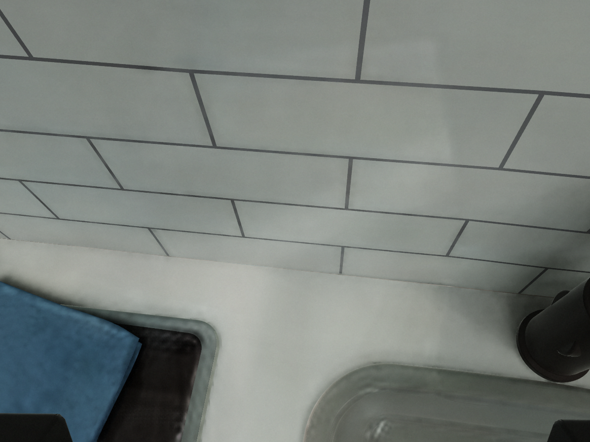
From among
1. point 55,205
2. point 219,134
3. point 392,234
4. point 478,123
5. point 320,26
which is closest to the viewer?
point 320,26

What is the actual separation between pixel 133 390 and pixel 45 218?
10.2 cm

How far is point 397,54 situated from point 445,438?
242 mm

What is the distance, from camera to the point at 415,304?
0.835 ft

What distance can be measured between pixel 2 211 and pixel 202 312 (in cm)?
11.8

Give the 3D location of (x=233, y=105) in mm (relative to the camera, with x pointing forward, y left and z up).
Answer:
(151, 20, 37)

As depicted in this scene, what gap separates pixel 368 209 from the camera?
7.76 inches

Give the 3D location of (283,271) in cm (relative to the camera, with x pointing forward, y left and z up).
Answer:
(26.7, 0.7, -2.9)

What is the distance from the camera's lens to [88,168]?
0.650 feet

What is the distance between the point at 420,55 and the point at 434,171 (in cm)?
5.4

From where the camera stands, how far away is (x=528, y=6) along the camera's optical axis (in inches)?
4.23

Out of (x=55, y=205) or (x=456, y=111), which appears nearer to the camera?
(x=456, y=111)

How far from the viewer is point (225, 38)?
0.127m

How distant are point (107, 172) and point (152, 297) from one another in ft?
0.295

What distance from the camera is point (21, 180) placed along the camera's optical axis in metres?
0.215

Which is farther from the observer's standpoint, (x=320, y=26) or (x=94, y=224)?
(x=94, y=224)

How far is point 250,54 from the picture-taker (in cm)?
13.1

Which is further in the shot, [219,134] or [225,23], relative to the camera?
[219,134]

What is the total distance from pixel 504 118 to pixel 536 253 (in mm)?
97

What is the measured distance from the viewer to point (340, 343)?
0.807 ft

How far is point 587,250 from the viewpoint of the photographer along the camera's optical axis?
0.203 m

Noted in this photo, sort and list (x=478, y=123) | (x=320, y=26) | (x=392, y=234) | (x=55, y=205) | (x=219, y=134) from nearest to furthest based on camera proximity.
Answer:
(x=320, y=26) → (x=478, y=123) → (x=219, y=134) → (x=392, y=234) → (x=55, y=205)

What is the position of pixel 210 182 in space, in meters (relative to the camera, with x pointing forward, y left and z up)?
(0.195, 0.035, 0.016)
